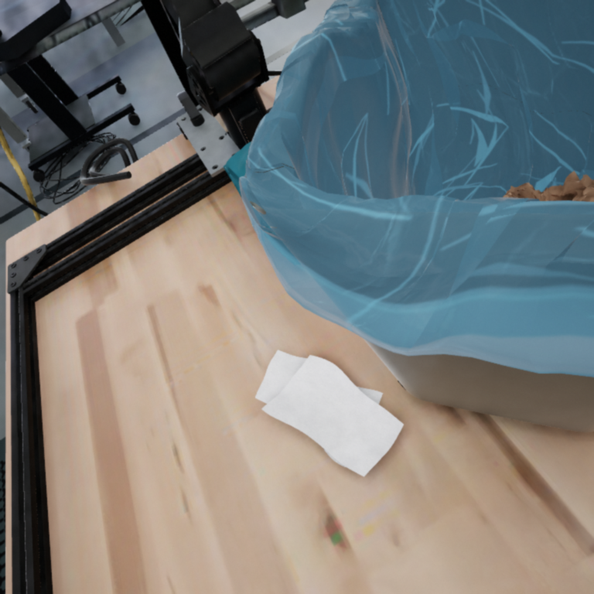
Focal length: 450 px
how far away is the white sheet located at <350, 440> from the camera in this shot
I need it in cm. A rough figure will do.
34

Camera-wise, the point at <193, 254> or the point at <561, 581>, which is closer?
point at <561, 581>

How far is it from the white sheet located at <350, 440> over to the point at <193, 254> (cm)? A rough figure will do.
30

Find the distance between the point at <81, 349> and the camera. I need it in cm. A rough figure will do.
50

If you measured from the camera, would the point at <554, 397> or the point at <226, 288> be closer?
point at <554, 397>

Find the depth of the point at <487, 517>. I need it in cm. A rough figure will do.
29

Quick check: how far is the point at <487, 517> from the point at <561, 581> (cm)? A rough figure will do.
5

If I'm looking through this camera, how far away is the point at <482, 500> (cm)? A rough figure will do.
29

